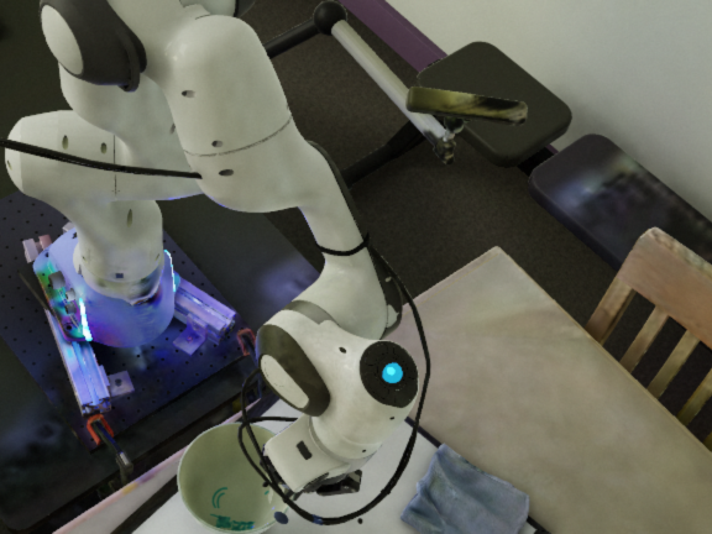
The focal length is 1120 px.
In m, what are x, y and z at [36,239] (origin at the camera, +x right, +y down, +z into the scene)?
(-0.499, -0.043, 1.760)

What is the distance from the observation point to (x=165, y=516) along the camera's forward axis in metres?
1.495

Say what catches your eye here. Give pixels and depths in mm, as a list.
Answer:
- blue-grey towel (449, 478): 1551 mm

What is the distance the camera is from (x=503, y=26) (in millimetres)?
2847

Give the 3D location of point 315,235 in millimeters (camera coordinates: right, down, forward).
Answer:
(-44, -34, 1223)

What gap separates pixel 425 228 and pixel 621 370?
115.2 centimetres

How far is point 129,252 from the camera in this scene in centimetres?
145.2

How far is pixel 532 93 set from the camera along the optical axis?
8.396ft

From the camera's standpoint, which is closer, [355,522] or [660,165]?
[355,522]

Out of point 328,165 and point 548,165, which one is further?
point 548,165

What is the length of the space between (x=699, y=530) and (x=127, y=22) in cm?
108.7

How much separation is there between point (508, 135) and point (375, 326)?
1.337 m

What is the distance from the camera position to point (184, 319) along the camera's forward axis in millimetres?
1694

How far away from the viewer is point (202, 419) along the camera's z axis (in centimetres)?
164.0

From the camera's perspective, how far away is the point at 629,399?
171.4 cm

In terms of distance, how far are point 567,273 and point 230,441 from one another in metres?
1.529

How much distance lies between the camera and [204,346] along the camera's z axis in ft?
5.529

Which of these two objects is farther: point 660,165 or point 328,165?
point 660,165
